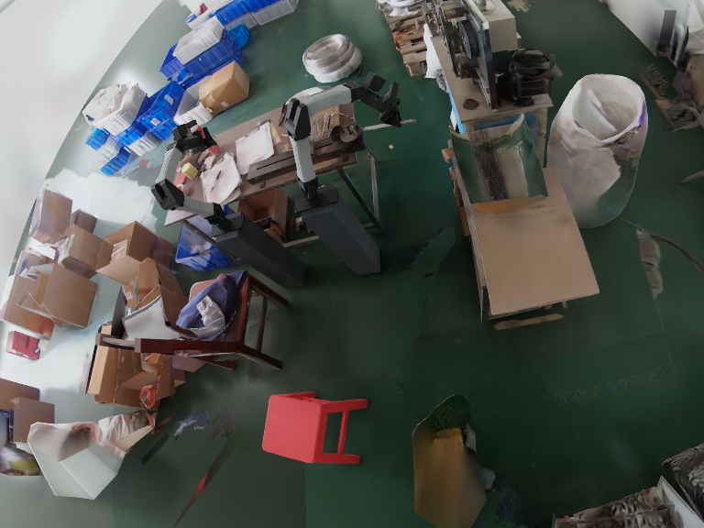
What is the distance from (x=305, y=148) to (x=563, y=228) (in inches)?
39.31

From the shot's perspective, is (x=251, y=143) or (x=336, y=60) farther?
(x=336, y=60)

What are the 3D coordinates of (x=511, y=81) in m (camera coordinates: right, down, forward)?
(0.652, -0.749, 1.228)

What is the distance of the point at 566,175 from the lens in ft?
4.535

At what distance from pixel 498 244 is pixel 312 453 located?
109.1 centimetres

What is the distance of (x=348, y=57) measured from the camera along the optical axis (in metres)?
2.726

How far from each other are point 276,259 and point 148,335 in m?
0.797

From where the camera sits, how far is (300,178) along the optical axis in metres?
1.343

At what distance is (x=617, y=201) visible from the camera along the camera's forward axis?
136.3 cm

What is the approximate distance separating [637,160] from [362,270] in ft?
5.061

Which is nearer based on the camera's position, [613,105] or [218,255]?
[613,105]

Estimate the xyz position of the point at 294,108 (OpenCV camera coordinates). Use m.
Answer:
(-0.197, -0.533, 1.134)

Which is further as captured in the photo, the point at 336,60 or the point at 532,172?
the point at 336,60

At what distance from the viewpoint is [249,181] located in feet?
5.440

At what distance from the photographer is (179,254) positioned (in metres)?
2.413

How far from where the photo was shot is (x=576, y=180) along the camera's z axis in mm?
1362

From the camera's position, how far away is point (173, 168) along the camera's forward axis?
1298 millimetres
